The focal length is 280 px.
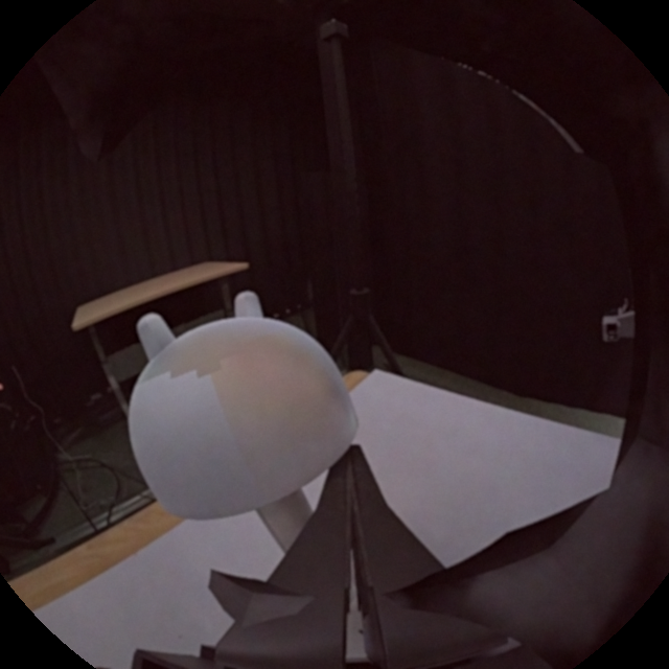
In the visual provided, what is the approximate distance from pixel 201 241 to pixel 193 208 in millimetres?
233

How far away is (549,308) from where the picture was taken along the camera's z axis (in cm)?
93.0

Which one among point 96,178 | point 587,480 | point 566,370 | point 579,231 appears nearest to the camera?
point 587,480

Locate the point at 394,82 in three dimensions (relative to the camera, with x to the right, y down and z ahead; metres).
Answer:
(0.296, -1.242, 0.979)

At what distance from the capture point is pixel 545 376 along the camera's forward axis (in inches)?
40.55

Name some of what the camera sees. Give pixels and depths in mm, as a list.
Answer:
- white desk lamp [212, 410]: 66 mm

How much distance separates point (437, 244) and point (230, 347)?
1315mm

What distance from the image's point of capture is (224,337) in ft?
0.266

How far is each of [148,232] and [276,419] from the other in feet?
6.092

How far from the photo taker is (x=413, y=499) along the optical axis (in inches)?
8.80

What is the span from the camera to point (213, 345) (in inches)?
3.05

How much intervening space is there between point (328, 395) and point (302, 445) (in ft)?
0.062

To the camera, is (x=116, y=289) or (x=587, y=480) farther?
(x=116, y=289)

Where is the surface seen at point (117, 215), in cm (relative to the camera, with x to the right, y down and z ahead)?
(-126.8, -69.4, 121.1)

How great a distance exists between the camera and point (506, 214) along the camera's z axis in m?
0.918

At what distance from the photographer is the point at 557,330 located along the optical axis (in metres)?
0.933

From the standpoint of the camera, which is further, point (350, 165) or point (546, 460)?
point (350, 165)

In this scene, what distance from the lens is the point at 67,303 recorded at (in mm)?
1076
